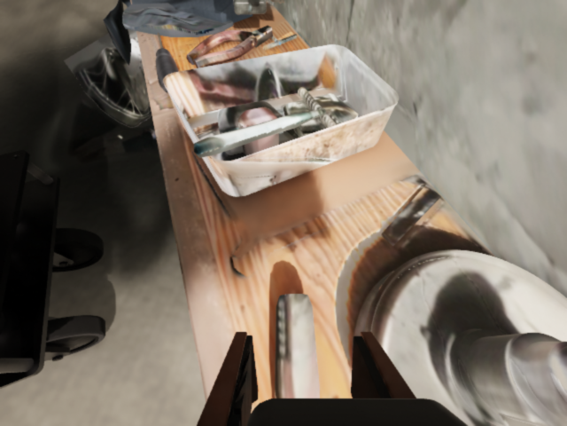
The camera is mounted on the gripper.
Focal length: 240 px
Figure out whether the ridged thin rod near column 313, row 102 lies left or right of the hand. right
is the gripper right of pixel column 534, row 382 no
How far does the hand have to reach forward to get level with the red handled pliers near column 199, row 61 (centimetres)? 27.6 cm
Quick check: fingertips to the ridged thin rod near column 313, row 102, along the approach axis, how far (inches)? 7.3 in
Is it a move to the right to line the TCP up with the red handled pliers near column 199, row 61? no
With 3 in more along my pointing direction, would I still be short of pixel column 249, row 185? yes
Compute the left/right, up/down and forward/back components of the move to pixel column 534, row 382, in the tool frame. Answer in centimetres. right 9.9 cm, down 1.4 cm, forward 0.7 cm
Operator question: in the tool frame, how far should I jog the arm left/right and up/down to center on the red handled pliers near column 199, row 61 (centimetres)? left 12.2 cm, up 22.2 cm
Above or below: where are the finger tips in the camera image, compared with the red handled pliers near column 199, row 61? below
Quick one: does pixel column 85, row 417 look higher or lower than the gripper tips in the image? lower
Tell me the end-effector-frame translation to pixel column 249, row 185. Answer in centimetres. left 3.9 cm, up 6.2 cm, forward 13.7 cm
